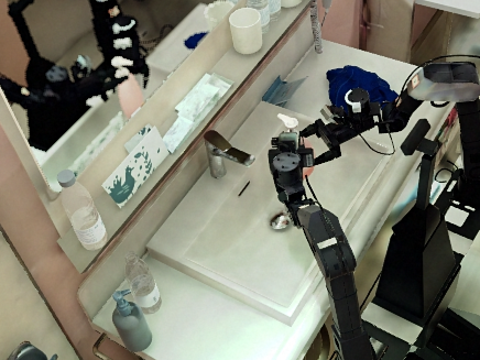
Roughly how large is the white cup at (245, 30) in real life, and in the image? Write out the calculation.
Physical size: about 11.9 cm
Endpoints: (244, 7), (247, 53)
Size in pixels = sqrt((247 - 244)^2 + (53 - 7)^2) = 46 px
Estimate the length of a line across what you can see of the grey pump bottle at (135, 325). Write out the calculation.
Physical size: about 6.8 cm
Endpoints: (119, 333), (146, 321)
Size in pixels = sqrt((146 - 119)^2 + (333 - 321)^2) = 30 px
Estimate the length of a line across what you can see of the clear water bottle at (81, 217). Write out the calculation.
Physical size: about 5.7 cm
Endpoints: (71, 222), (96, 210)
Size in pixels = sqrt((96 - 71)^2 + (222 - 210)^2) = 28 px
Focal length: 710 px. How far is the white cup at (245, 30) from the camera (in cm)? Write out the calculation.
Distance = focal length * physical size / size in pixels = 710 * 11.9 / 46 = 183.7 cm
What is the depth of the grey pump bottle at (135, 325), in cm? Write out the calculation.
Distance = focal length * physical size / size in pixels = 710 * 6.8 / 30 = 160.9 cm
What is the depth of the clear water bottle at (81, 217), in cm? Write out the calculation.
Distance = focal length * physical size / size in pixels = 710 * 5.7 / 28 = 144.5 cm
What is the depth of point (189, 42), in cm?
172.7
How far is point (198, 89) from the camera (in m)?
1.786
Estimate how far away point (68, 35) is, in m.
1.365
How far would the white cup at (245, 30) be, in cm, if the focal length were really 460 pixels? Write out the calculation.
Distance = focal length * physical size / size in pixels = 460 * 11.9 / 46 = 119.0 cm
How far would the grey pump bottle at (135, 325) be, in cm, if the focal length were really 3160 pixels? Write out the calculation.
Distance = focal length * physical size / size in pixels = 3160 * 6.8 / 30 = 716.3 cm
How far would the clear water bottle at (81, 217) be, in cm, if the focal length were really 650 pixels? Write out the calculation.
Distance = focal length * physical size / size in pixels = 650 * 5.7 / 28 = 132.3 cm
